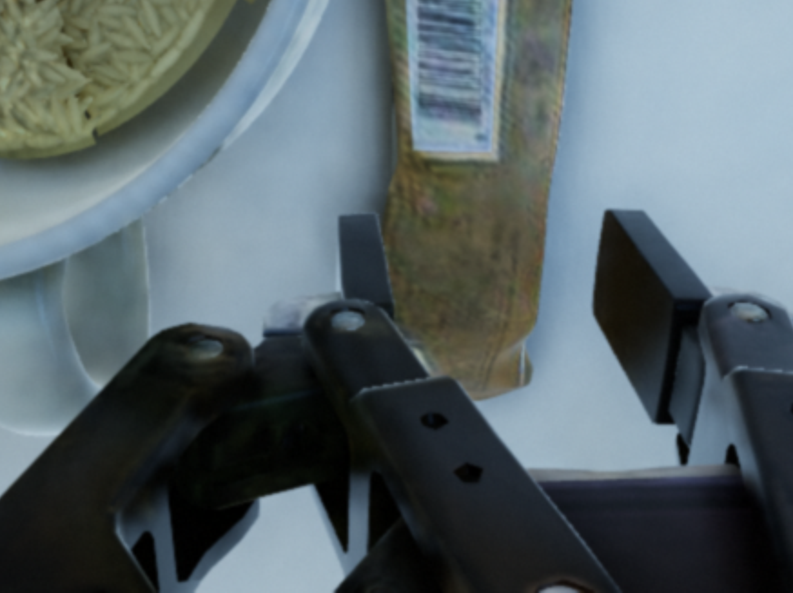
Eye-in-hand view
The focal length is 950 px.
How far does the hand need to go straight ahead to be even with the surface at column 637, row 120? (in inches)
Still 1.3 in.
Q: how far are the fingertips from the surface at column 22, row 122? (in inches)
The surface at column 22, row 122 is 3.4 in away.
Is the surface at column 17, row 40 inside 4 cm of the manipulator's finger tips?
no
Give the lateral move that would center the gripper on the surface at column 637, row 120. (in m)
Just about 0.038 m right.
